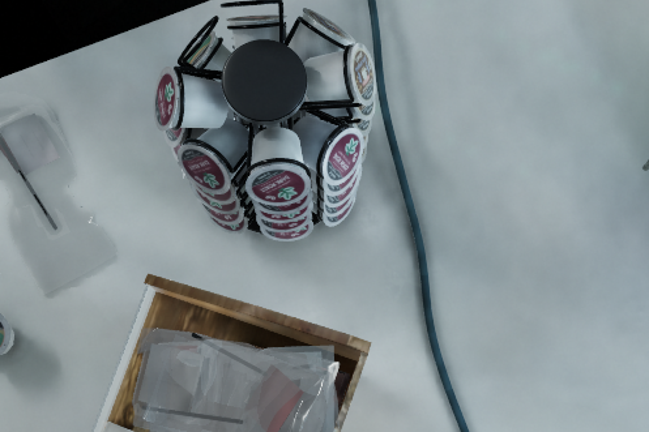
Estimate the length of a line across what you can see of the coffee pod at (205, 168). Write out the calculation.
True size ~ 4.9 cm
Opposite edges: (177, 158), (232, 178)
Apparent size = sqrt((232 - 177)**2 + (178 - 158)**2) = 59 px
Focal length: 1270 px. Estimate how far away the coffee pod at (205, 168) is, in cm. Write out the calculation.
Distance = focal length * true size / apparent size = 1270 * 4.9 / 59 = 105.5 cm
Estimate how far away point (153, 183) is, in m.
1.29
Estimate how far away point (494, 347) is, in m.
1.31
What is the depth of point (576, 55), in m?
1.37
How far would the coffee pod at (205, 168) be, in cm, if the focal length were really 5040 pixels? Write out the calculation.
Distance = focal length * true size / apparent size = 5040 * 4.9 / 59 = 418.6 cm
